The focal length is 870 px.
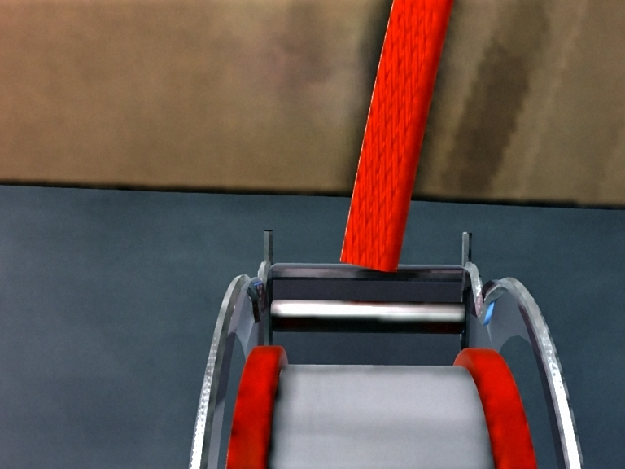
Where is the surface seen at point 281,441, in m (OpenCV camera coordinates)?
(-0.002, 0.015, 0.063)

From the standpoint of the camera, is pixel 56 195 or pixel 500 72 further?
pixel 56 195

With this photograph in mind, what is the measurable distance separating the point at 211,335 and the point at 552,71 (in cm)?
15.6

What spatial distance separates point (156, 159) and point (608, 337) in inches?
6.74

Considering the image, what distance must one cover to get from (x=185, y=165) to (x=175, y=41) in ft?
0.056

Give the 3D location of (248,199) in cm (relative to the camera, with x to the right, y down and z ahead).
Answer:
(-1.8, -1.0, 24.9)

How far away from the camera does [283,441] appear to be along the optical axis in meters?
0.063

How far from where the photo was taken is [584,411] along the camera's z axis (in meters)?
0.251

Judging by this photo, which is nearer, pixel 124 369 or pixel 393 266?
pixel 393 266

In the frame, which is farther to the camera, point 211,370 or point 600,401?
point 600,401

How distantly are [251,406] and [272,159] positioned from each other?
0.062 m

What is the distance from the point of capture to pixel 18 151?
12.2cm

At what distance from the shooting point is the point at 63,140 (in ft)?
0.399

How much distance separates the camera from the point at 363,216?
0.095 m

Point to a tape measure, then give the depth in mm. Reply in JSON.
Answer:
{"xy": [331, 330], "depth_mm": 97}

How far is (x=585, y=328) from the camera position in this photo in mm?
249

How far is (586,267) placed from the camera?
0.247 meters

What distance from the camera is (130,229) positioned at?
0.250m
